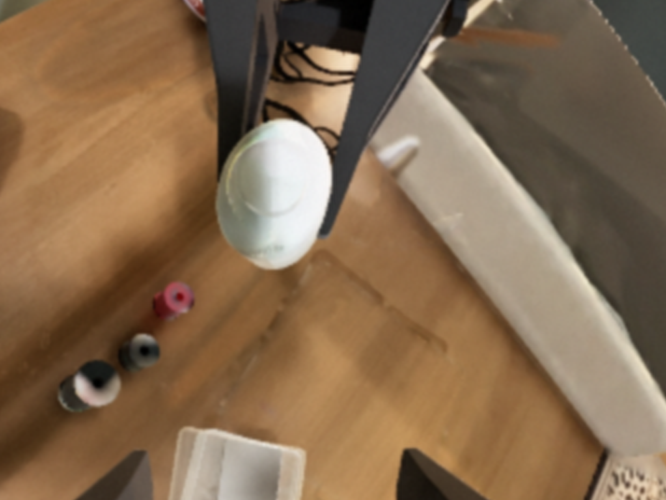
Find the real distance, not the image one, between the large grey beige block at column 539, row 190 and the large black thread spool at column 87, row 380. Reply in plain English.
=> Looks like 0.334 metres.
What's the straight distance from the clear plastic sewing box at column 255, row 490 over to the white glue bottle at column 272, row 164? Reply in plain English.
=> Around 0.231 metres.
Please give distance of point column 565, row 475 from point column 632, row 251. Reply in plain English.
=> 0.206 metres or so.
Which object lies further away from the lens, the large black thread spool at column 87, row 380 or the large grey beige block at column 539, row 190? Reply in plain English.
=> It would be the large grey beige block.
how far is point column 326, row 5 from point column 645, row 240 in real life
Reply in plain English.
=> Just about 0.433 metres.
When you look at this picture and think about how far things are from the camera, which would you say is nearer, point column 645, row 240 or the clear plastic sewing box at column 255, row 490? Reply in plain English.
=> The clear plastic sewing box at column 255, row 490 is closer to the camera.
